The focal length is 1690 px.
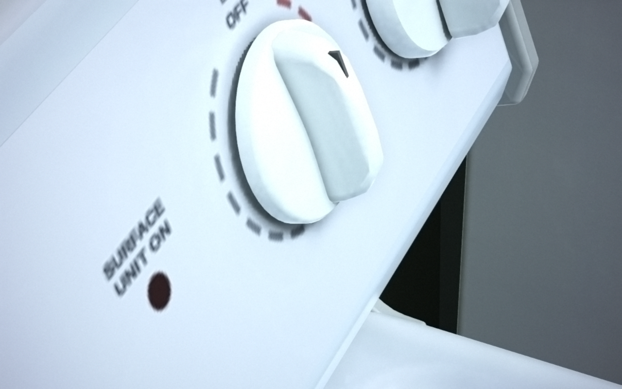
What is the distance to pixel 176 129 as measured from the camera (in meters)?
0.36

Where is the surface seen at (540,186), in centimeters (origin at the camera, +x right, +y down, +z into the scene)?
(11.2, -0.4, 82.8)

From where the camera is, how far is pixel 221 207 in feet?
1.24

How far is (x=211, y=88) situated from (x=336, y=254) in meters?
0.07

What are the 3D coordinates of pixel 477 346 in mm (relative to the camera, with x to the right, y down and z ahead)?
(58, 53, 590)

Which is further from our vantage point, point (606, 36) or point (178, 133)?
point (606, 36)

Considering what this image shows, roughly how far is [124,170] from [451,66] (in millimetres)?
152

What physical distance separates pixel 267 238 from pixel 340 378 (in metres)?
0.19

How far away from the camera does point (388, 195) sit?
1.456 ft

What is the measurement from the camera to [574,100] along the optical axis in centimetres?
78.7

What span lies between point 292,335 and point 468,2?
10.4 centimetres

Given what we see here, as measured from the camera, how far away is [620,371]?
2.894 ft

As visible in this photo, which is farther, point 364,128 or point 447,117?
point 447,117

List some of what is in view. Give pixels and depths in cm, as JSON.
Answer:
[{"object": "stove knob", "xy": [303, 147], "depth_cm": 39.0}]

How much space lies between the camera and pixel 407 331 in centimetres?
59.6

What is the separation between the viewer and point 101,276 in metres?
0.34

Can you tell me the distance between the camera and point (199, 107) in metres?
0.37

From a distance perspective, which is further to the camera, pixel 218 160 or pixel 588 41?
pixel 588 41
